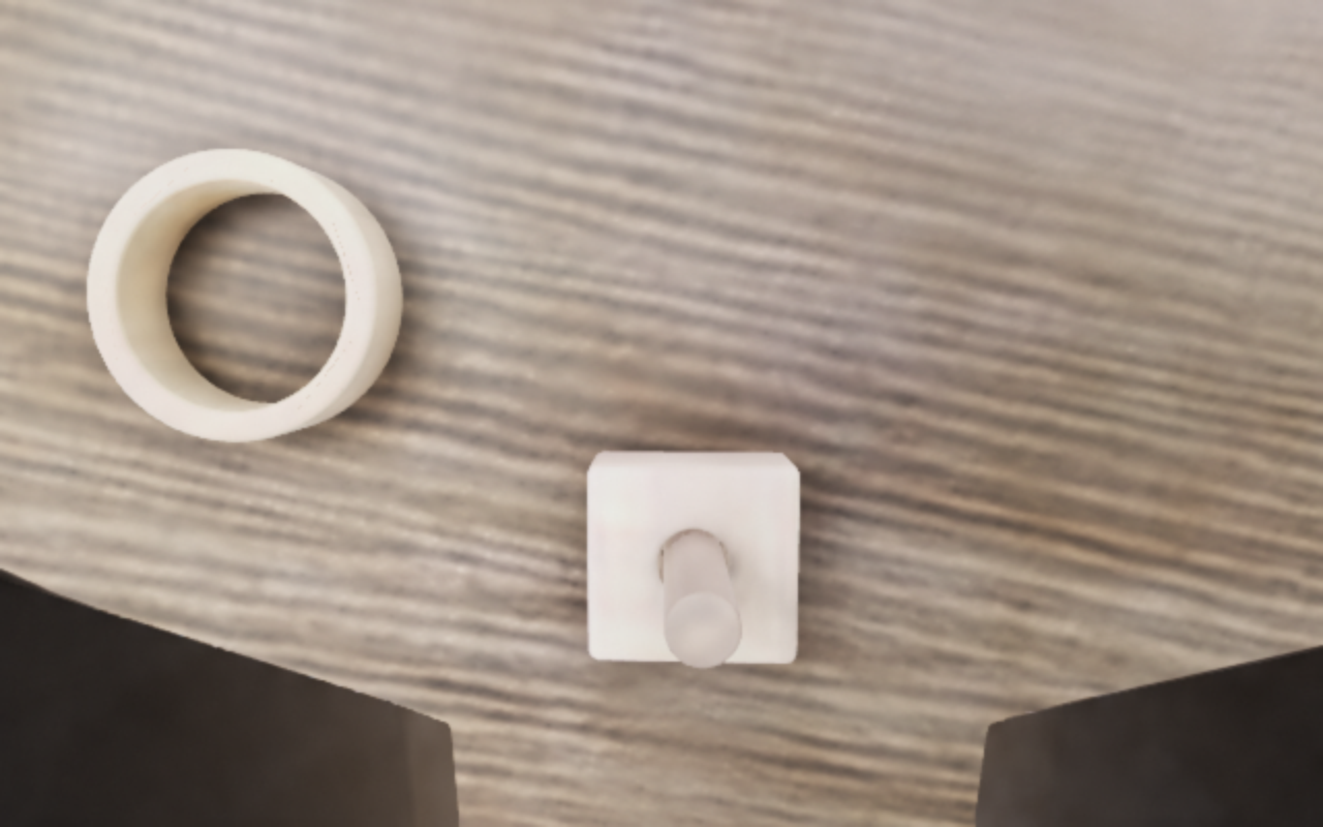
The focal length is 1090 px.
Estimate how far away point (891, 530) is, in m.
0.170
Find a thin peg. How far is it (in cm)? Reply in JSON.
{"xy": [693, 565], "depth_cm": 13.3}
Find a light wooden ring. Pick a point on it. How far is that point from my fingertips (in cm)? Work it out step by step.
Where the fingertips would meet: at (718, 770), depth ≈ 9.7 cm
Light wooden ring: at (122, 259), depth ≈ 15.1 cm
Forward = object depth - fingertip depth = 15.1 - 9.7 = 5.4 cm
Right of the fingertips ≈ -8.0 cm
Down from the fingertips ≈ -5.3 cm
Distance = √(forward² + right² + down²) = √(5.4² + (-8.0)² + (-5.3)²) = 11.0 cm
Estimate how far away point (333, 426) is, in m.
0.168
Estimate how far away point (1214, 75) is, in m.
0.164
